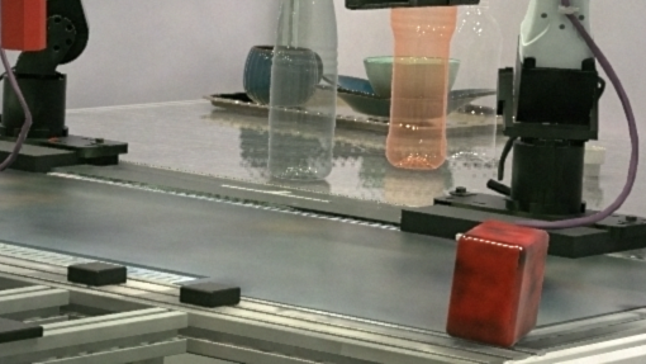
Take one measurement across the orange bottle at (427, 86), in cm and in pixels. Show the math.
Physical span ≈ 5.5 cm
Opposite edges: (391, 86), (447, 87)
Apparent span = sqrt((447 - 391)^2 + (87 - 86)^2) = 56 px
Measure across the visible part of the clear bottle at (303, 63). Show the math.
Physical span ≈ 6.3 cm
Opposite edges: (272, 62), (338, 65)
Apparent span = sqrt((338 - 272)^2 + (65 - 62)^2) = 66 px
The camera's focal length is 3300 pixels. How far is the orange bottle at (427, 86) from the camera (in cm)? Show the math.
Distance from the camera = focal length * physical span / apparent span = 3300 * 5.5 / 56 = 324.1 cm
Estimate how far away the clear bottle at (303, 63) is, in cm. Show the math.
Distance from the camera = focal length * physical span / apparent span = 3300 * 6.3 / 66 = 315.0 cm
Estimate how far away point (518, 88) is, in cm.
286.2
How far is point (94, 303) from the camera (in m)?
2.466
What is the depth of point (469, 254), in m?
2.317
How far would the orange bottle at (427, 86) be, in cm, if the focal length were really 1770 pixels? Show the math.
Distance from the camera = focal length * physical span / apparent span = 1770 * 5.5 / 56 = 173.8 cm
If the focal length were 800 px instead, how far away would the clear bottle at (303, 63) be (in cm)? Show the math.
Distance from the camera = focal length * physical span / apparent span = 800 * 6.3 / 66 = 76.4 cm
